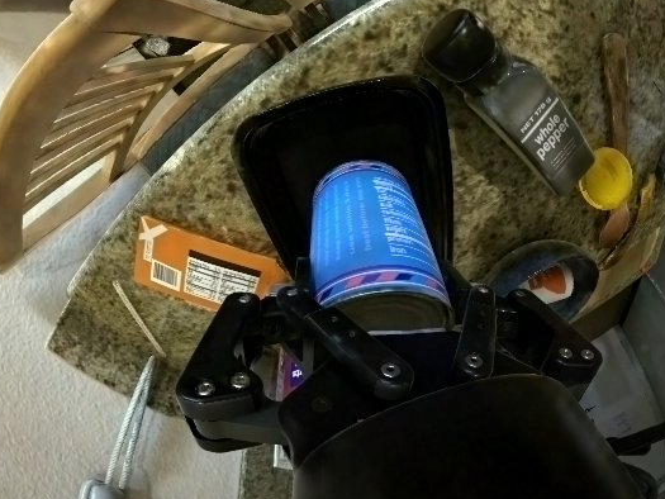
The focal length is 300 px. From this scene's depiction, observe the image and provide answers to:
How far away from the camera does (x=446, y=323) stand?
0.143 meters

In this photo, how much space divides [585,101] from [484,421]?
325mm

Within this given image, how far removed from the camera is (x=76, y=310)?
0.383 metres

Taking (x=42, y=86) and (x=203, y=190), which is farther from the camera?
(x=203, y=190)

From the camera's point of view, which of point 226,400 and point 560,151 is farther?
point 560,151

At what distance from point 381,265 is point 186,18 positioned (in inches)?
9.57

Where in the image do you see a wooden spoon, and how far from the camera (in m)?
(614,90), 0.176 m

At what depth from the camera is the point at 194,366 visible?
0.076 metres

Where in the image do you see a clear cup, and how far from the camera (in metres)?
(661,167), 0.224 metres

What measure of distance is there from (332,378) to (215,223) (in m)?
0.244

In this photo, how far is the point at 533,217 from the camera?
0.958ft

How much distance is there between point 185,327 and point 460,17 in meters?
0.489

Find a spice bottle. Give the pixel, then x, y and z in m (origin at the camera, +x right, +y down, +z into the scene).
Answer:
[554,156], at (0.173, -0.069, 0.182)

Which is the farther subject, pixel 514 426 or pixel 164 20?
pixel 164 20

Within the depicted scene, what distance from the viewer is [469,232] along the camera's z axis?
303 mm

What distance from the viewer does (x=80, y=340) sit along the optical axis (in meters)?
0.369

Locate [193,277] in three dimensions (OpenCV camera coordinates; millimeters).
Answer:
(-140, 30, 282)

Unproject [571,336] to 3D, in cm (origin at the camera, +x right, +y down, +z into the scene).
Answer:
(9.1, 3.5, 8.6)

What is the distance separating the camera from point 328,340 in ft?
0.291

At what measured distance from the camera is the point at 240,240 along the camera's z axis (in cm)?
30.1
